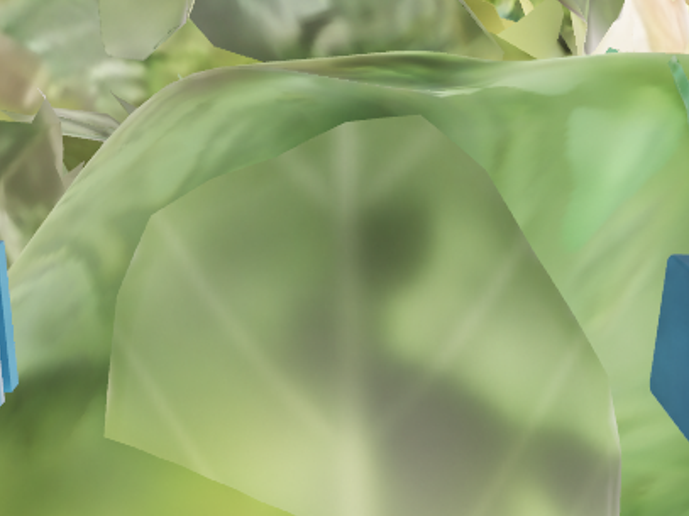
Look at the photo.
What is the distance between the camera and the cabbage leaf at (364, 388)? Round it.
Maybe 0.09 meters.

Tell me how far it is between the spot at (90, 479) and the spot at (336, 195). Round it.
I'd say 0.04 meters.

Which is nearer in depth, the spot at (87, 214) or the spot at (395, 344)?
It's the spot at (395, 344).

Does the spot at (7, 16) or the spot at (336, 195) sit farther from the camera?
It would be the spot at (7, 16).

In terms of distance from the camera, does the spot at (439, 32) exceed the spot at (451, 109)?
yes

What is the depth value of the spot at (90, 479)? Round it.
About 0.09 meters from the camera.

